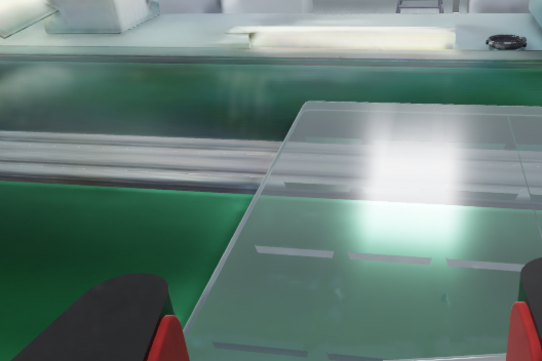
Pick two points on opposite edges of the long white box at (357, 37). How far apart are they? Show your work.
Physical size ≈ 26.0 cm
Opposite edges: (248, 37), (455, 37)
Size in the image = 455 − 248 = 207 px
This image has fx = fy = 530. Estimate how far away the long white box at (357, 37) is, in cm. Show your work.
Distance from the camera = focal length × physical size ÷ size in the image = 530 × 26.0 ÷ 207 = 66.6 cm
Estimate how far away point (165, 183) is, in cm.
37.9
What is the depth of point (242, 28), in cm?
69.8
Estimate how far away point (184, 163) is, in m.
0.41
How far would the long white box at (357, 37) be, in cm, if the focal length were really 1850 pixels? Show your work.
Distance from the camera = focal length × physical size ÷ size in the image = 1850 × 26.0 ÷ 207 = 232.4 cm
